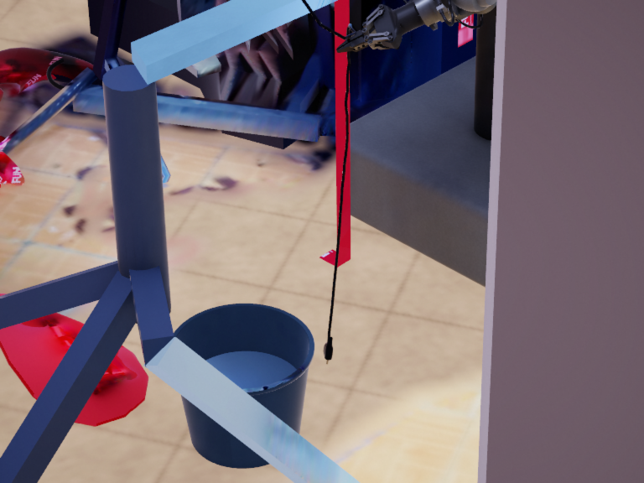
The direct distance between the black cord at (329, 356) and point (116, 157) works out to 0.76 m.
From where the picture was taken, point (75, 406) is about 3.93 m away.
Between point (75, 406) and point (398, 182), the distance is 1.08 m.
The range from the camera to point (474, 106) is 4.87 m.
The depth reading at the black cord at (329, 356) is 4.36 m.
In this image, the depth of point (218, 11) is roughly 3.93 m.
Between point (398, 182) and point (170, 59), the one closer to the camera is point (170, 59).
